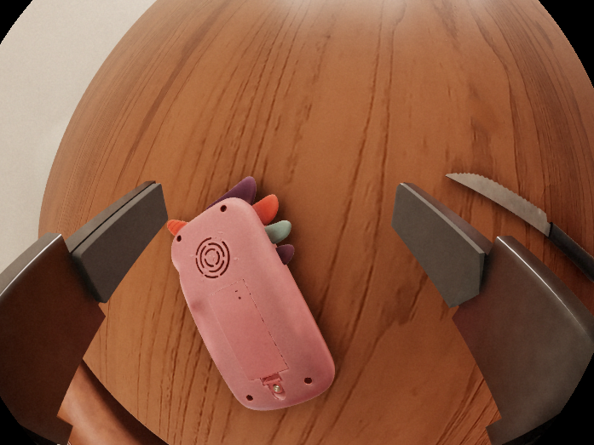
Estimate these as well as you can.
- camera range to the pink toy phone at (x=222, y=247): 12.4 cm
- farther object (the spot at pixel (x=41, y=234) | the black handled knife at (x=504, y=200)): The spot at pixel (x=41, y=234)
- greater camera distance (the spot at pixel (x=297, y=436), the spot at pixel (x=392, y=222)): The spot at pixel (x=297, y=436)
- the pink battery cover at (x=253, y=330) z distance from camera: 11.0 cm
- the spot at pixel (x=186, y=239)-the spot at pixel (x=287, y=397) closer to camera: The spot at pixel (x=287, y=397)
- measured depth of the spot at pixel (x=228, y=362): 11.0 cm
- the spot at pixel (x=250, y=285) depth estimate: 11.6 cm
